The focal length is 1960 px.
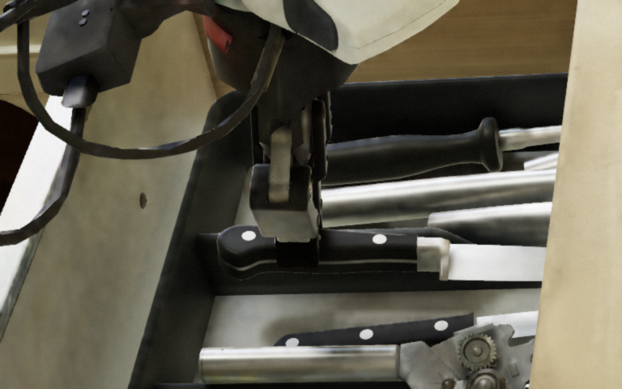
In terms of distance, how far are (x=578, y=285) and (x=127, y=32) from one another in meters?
0.229

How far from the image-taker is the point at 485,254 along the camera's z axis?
99.4 centimetres

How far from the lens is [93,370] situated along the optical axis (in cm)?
97.2

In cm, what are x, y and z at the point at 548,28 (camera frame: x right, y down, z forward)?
(13.3, -9.3, 109.9)

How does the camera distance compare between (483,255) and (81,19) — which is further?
(483,255)

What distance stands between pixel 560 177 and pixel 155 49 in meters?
0.331

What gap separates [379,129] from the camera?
3.648ft

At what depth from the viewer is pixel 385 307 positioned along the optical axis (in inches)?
40.58

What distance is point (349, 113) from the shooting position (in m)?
1.110

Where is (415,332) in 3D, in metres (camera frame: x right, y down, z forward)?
(0.054, 0.070, 0.998)

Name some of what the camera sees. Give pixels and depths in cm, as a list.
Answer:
- can opener (459, 361): 94.2 cm
- knife (379, 252): 99.2 cm
- black handled sharpening steel (405, 162): 108.7 cm

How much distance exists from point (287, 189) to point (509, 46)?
263mm

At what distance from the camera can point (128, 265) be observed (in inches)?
40.29

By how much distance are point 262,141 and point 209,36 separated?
0.054 m

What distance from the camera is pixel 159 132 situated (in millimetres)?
1076

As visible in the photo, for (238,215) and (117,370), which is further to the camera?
(238,215)

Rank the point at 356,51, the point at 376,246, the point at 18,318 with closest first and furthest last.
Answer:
the point at 356,51 < the point at 18,318 < the point at 376,246

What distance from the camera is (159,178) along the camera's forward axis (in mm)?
1075
